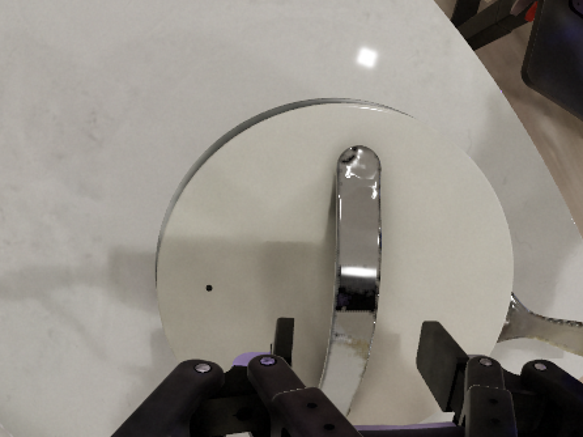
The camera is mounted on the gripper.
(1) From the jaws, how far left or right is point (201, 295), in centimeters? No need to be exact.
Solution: left by 8
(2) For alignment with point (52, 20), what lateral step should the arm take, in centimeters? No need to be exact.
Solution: left by 24
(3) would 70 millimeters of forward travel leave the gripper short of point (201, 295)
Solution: no
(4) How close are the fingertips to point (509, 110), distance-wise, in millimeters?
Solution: 260
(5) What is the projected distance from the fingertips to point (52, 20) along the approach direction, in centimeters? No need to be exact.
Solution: 16
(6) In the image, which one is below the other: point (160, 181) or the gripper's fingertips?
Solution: the gripper's fingertips
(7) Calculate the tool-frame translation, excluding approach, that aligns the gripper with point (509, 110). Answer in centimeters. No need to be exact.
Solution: right by 16; up by 12
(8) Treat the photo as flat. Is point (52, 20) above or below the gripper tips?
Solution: above
